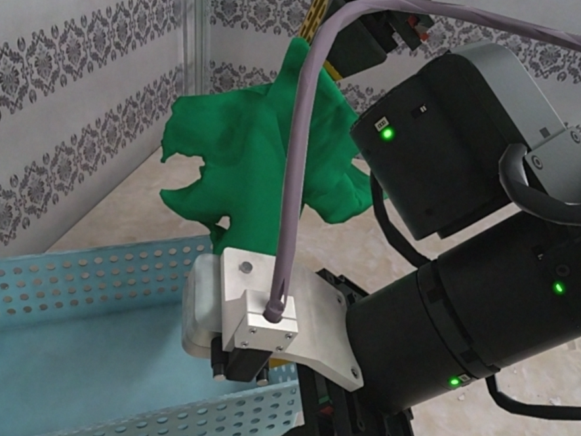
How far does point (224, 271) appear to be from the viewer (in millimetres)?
217

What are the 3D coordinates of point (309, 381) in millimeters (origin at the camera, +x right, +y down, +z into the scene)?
(9, 75, 229)

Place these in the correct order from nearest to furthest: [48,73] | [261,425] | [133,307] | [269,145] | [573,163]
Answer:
[573,163] < [269,145] < [261,425] < [133,307] < [48,73]

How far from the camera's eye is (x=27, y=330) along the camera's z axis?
50.5 cm

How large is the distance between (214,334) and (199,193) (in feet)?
0.684

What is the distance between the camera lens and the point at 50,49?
59.0cm

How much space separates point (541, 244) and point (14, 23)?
0.543m

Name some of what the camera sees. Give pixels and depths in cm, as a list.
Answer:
- light blue plastic basket (33, 430): 41.4 cm

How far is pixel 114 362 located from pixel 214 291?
0.321 m

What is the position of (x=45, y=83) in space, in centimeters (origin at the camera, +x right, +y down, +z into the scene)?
(-28.2, -15.3, 59.0)

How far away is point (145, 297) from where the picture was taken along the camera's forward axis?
21.41 inches

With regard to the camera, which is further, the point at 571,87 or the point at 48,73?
the point at 571,87

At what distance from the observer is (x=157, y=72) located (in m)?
0.859

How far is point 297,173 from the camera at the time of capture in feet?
0.577

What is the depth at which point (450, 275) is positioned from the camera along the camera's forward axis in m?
0.215

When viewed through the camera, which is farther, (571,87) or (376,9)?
(571,87)

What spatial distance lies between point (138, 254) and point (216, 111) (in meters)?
0.205

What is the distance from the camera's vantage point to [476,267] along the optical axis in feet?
0.685
